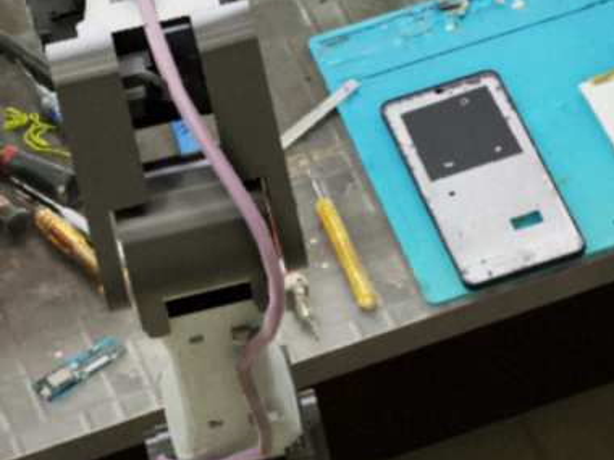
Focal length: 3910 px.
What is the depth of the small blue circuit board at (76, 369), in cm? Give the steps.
Physical size ≈ 5.4 cm
Edge pixels: (40, 394), (118, 342)
Size in pixels = √((118 - 40)² + (394 - 342)²) = 94 px
Distance = focal length · physical size / size in pixels = 3910 · 5.4 / 94 = 224.6 cm
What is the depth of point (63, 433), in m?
2.143
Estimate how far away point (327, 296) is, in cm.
220.1
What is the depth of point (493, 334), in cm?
319.5
